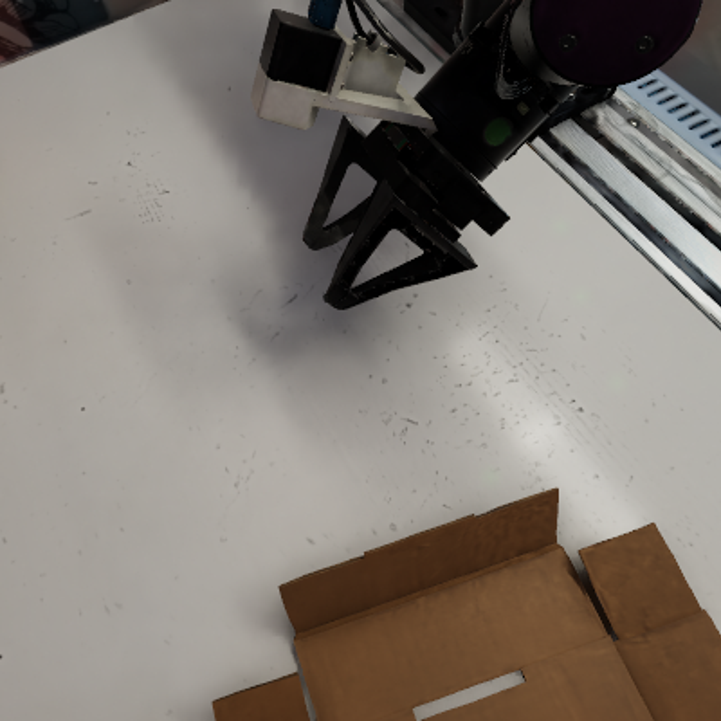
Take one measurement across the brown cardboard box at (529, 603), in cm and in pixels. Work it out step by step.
Actual size ≈ 21.0 cm
Edges: (283, 603), (698, 603)
Size in pixels = 698 - 283 = 415 px
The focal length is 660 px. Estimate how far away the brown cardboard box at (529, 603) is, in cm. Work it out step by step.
Distance from the camera = focal length * actual size / size in pixels = 660 * 21.0 / 415 = 33.4 cm
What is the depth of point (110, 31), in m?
0.636
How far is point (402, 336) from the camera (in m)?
0.442
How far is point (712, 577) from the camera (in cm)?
35.2
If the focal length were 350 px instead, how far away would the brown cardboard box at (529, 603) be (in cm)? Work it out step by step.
Distance from the camera = focal length * actual size / size in pixels = 350 * 21.0 / 415 = 17.7 cm
